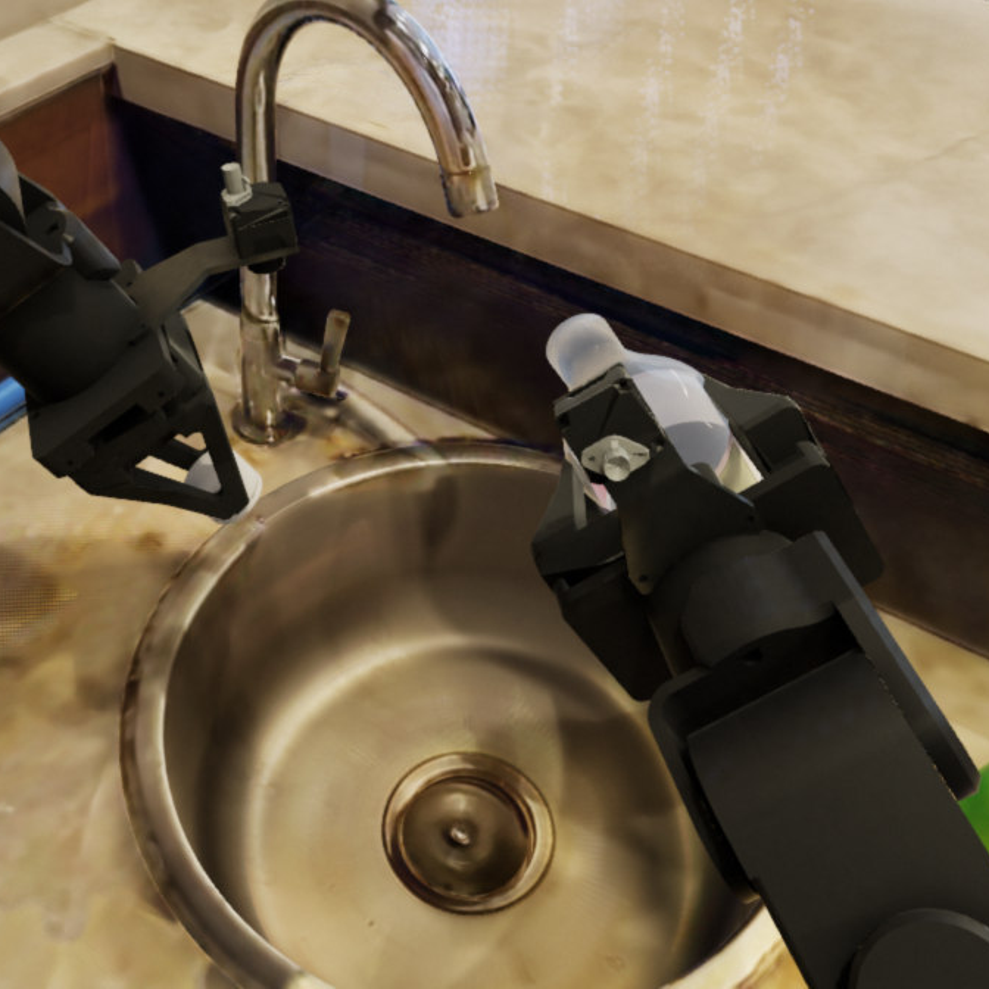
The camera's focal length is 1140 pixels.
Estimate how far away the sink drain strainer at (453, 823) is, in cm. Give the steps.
True size ≈ 8.2 cm
Edge pixels: (421, 791), (510, 880)
Apparent size = √((510 - 421)² + (880 - 791)²) = 126 px
Depth = focal length × true size / apparent size = 1140 × 8.2 / 126 = 74.2 cm
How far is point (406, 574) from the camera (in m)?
0.823
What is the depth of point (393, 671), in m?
0.821
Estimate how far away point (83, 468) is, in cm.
46.1
